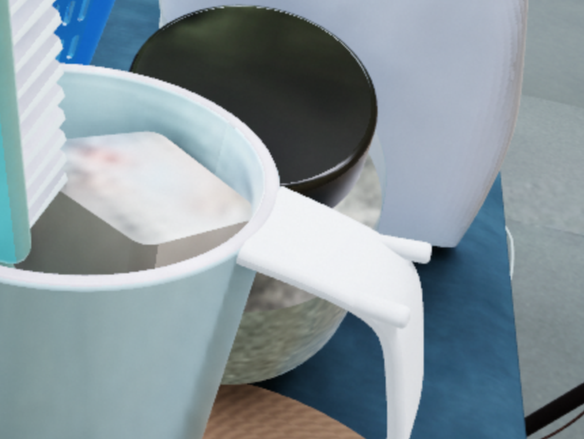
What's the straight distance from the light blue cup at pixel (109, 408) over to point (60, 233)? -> 0.039 m
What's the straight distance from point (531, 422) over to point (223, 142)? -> 0.885 m
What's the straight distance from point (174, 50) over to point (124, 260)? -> 0.083 m
